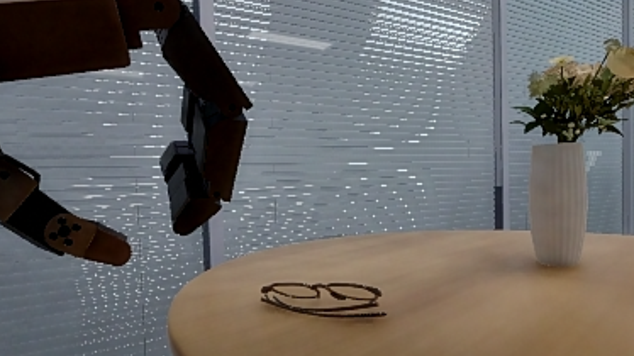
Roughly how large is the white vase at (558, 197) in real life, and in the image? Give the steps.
Physical size ≈ 18.5 cm
Edges: (558, 144), (558, 265)
Apparent size = 265 - 144 = 121 px
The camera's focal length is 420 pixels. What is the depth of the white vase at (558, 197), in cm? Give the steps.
Distance from the camera = focal length · physical size / apparent size = 420 · 18.5 / 121 = 64.2 cm
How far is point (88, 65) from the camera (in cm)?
21.9
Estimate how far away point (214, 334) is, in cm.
40.5
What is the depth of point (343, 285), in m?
0.440
